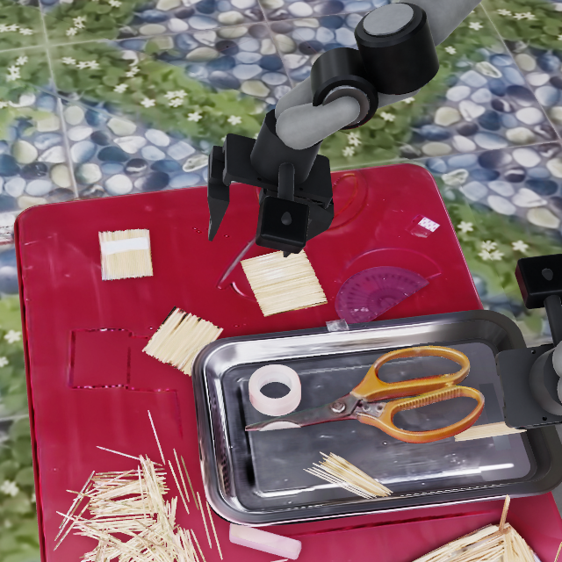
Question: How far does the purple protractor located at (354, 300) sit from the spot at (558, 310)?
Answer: 0.26 m

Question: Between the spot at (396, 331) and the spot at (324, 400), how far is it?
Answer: 0.10 m

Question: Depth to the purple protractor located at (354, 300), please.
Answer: 1.34 m

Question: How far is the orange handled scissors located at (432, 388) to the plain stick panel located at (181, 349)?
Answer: 0.24 m

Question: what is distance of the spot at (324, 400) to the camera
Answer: 1.26 m

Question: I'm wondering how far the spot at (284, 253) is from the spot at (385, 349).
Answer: 0.14 m

